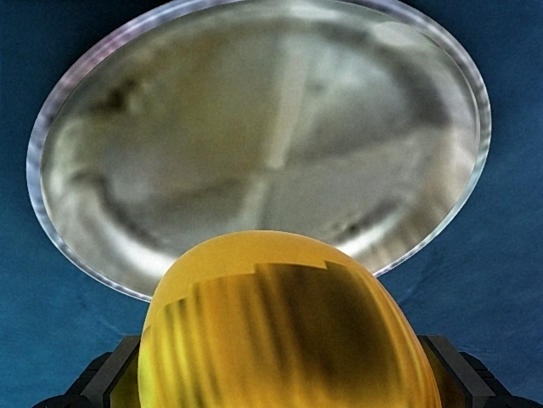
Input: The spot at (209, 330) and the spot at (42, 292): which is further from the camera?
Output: the spot at (42, 292)
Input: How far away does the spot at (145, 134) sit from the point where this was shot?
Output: 150 millimetres
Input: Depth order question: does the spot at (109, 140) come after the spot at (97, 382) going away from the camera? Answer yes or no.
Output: yes
